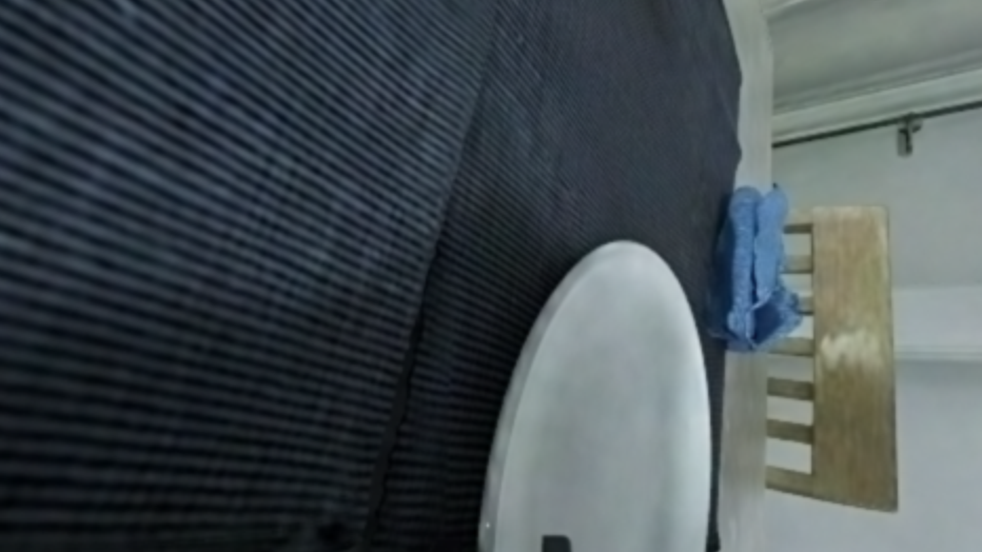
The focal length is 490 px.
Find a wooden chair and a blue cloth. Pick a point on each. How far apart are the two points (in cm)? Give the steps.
Wooden chair: at (858, 397), depth ≈ 67.6 cm
Blue cloth: at (768, 317), depth ≈ 33.0 cm
Difference in the image plane ≈ 30.6 cm
Depth difference = 67.6 - 33.0 = 34.6 cm
Total distance = √(difference in the image plane² + depth difference²) = √(30.6² + 34.6²) = 46.2 cm
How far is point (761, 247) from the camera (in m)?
0.338
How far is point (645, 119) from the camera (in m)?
0.269
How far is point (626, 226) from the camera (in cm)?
24.4
